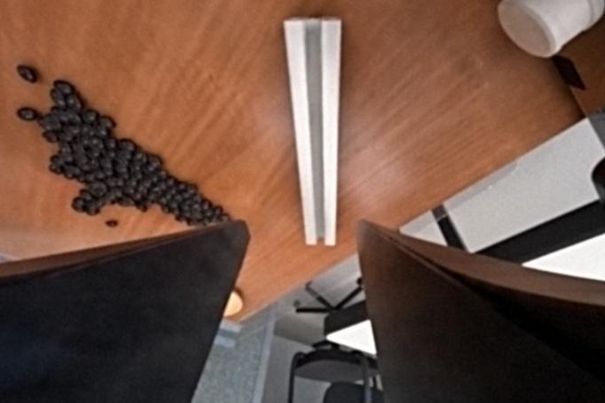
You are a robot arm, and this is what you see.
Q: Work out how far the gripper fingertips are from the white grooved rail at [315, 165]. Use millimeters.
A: 44 mm
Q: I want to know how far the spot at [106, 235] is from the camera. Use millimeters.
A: 200 mm
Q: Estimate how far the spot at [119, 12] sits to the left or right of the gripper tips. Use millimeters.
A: left 81 mm
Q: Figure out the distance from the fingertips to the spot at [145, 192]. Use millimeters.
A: 135 mm
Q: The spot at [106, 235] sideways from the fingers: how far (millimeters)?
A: left 181 mm
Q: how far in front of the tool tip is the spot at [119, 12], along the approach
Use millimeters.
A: 64 mm
